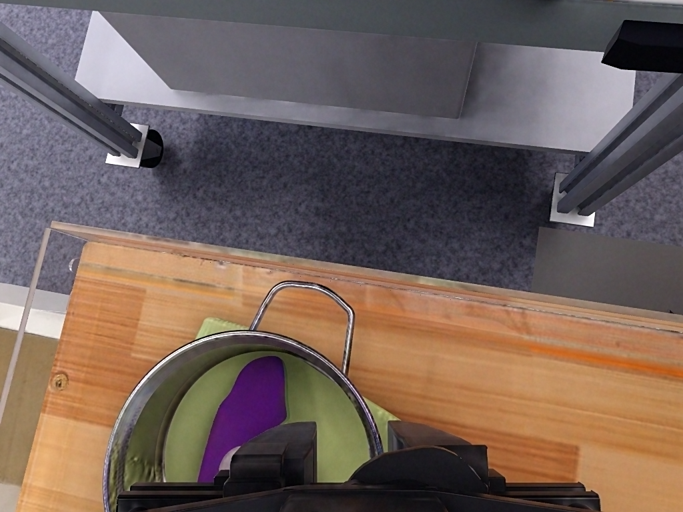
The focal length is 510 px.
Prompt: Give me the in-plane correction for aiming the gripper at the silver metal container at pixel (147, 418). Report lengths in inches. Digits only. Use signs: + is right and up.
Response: -2.9, 0.3

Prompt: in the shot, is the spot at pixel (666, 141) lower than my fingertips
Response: no

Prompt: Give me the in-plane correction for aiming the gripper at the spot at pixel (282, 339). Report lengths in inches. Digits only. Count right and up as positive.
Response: -0.9, 1.4

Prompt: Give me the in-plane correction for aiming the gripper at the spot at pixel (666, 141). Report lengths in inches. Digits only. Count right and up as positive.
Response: 10.2, 7.5

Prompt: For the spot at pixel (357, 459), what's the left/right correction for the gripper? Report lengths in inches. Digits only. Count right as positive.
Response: 0.1

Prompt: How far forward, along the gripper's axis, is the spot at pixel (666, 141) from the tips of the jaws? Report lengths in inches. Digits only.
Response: 9.3

